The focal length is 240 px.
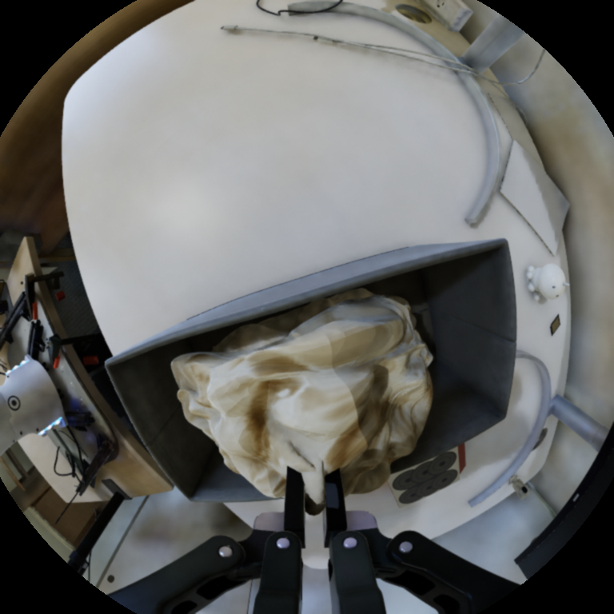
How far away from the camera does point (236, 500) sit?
148 mm

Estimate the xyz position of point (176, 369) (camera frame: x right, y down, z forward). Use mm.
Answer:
(-97, 46, 157)

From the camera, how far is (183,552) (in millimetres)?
634

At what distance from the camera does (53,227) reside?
0.60 metres

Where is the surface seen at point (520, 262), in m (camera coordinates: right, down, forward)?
(0.297, -0.062, 0.240)

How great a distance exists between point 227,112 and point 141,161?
12.4 cm

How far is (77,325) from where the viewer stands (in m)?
1.08

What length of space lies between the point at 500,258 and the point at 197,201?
280 millimetres

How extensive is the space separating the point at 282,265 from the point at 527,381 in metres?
0.43

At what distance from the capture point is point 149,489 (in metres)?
0.37

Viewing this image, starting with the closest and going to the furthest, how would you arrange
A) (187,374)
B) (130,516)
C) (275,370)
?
(275,370) → (187,374) → (130,516)

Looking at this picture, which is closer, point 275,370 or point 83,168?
point 275,370

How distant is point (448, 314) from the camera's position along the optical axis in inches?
8.08

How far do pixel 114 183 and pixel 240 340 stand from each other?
0.28 meters

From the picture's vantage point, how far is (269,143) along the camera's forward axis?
0.710 feet

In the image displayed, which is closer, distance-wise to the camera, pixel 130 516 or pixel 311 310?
pixel 311 310

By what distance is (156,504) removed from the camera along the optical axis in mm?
999
